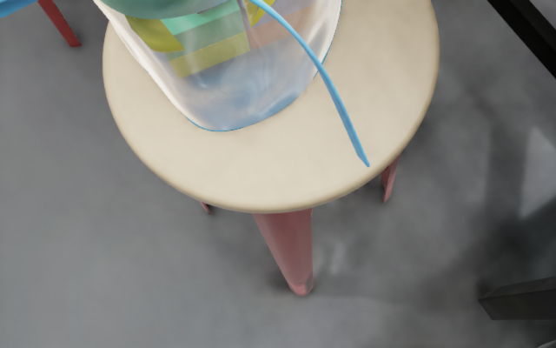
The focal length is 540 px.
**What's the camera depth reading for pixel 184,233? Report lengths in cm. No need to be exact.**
Pixel 184,233 sits about 119 cm away.

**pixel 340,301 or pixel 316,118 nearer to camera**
Pretty sure it's pixel 316,118.

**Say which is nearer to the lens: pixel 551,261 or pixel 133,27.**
Pixel 133,27 is nearer the lens.

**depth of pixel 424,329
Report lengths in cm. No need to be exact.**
Somewhere near 110 cm.

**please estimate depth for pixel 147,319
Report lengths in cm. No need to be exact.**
Approximately 115 cm.

